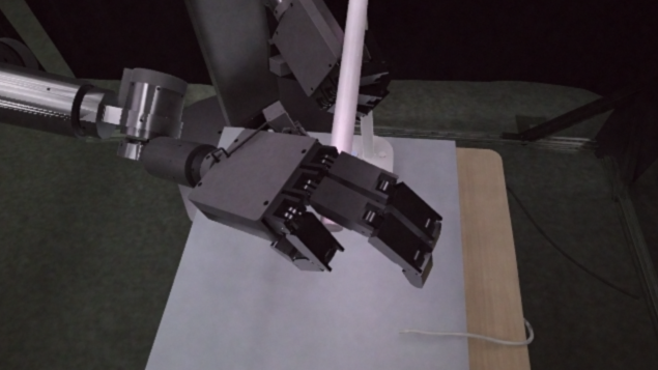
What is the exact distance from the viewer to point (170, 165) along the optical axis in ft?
1.486

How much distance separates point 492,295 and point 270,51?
1.768ft

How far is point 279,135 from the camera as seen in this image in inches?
16.06

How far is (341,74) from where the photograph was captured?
0.487 metres

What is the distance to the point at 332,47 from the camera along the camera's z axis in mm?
526

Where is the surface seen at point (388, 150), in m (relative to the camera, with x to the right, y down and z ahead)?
(0.116, -0.067, 0.834)

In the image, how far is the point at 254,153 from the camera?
40.4cm

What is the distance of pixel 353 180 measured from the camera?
0.350m

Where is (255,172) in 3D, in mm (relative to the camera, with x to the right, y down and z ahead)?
(-67, -11, 384)

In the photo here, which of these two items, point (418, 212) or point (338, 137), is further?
point (338, 137)

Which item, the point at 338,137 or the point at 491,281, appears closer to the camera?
the point at 338,137

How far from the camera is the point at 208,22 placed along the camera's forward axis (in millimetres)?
820

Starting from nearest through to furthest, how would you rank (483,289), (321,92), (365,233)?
(365,233) → (321,92) → (483,289)

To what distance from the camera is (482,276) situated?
745 mm

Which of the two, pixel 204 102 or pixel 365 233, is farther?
pixel 204 102

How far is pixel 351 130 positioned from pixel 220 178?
0.148 m

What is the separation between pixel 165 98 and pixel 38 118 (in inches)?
5.71

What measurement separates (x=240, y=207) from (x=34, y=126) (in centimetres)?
32.6

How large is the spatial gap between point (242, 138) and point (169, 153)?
0.090m

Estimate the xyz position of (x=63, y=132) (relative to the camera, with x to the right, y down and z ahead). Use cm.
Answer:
(-31.8, -6.3, 50.9)

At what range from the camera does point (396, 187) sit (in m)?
0.362

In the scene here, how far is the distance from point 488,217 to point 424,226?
1.643ft

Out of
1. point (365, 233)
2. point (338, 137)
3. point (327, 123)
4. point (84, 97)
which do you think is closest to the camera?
point (365, 233)
